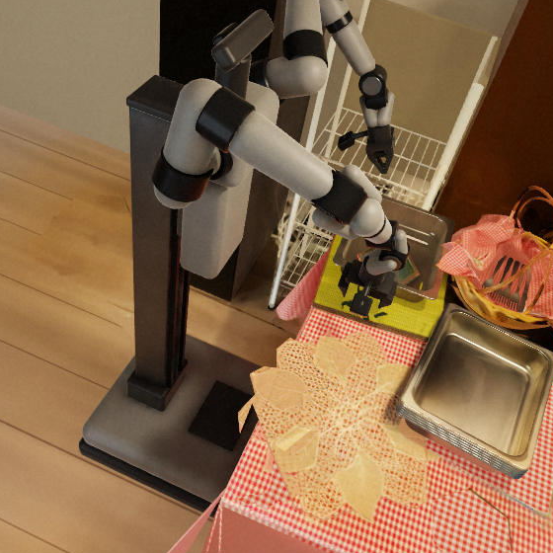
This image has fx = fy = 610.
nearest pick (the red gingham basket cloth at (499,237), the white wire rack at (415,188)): the red gingham basket cloth
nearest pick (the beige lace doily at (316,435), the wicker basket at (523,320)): the beige lace doily
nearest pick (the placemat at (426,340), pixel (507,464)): pixel (507,464)
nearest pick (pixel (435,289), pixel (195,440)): pixel (435,289)
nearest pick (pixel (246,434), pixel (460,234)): pixel (460,234)
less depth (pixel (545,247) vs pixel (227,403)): pixel (545,247)
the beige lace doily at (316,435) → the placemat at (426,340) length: 0.38 m
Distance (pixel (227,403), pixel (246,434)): 0.11 m
